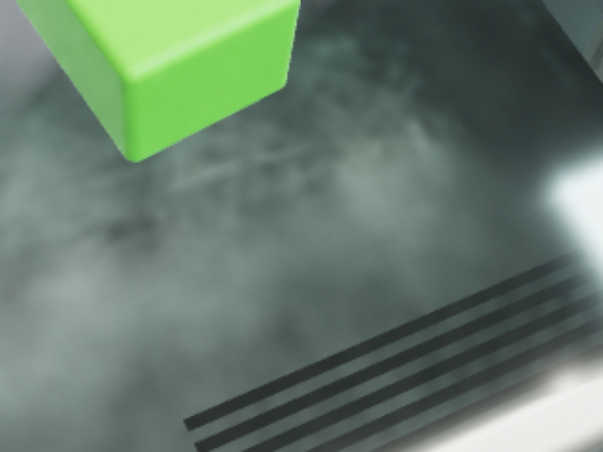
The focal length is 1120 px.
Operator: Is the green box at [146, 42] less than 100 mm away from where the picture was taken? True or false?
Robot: False
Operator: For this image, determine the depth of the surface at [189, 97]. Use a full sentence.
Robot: The z-distance from the camera to the surface at [189, 97] is 247 mm.
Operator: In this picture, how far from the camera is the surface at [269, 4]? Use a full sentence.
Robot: The distance between the lens and the surface at [269, 4] is 240 mm.
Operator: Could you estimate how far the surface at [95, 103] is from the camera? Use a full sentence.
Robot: The scene depth at the surface at [95, 103] is 256 mm.
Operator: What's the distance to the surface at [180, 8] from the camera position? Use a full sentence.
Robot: The surface at [180, 8] is at a depth of 236 mm.
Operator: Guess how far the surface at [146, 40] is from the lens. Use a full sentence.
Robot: Seen from the camera, the surface at [146, 40] lies at a depth of 231 mm.
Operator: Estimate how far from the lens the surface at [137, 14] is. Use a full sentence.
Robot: Judging by eye, the surface at [137, 14] is 234 mm from the camera.
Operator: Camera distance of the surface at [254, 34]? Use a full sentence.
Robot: From where the picture was taken, the surface at [254, 34] is about 242 mm away.
